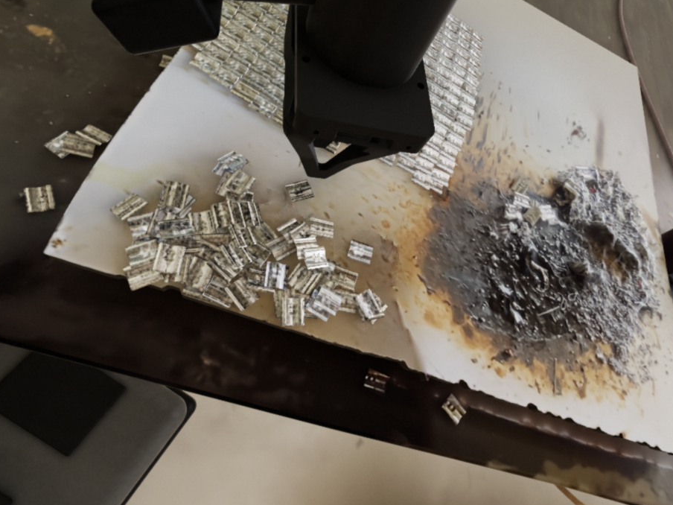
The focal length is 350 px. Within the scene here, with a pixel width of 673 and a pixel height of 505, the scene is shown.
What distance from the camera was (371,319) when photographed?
0.244m

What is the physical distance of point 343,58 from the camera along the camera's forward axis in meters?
0.150

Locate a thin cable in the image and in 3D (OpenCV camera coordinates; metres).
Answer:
[578,503], at (0.219, 0.226, 0.313)

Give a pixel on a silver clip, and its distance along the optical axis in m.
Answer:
(237, 183), 0.246 m

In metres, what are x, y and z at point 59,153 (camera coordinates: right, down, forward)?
(-0.190, -0.069, 0.251)

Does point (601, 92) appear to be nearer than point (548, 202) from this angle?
No

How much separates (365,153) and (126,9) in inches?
4.93

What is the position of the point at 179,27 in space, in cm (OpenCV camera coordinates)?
(-6.1, -8.8, 13.9)

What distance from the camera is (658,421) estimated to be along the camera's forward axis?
0.946 feet

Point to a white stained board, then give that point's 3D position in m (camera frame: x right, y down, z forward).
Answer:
(573,176), at (0.245, -0.078, 0.353)

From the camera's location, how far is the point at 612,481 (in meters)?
0.288

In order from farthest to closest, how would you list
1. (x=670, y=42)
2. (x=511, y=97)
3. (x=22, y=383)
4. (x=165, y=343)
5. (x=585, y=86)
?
1. (x=22, y=383)
2. (x=670, y=42)
3. (x=585, y=86)
4. (x=511, y=97)
5. (x=165, y=343)

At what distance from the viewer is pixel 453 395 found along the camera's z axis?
275 mm

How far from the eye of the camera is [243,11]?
0.305 meters

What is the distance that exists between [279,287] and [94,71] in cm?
22.7

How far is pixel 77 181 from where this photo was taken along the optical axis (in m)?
0.250

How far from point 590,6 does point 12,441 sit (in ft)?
4.308

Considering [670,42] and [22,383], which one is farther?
[22,383]

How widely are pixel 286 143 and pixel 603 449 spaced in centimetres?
37.0

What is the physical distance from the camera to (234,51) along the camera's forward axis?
0.290 meters
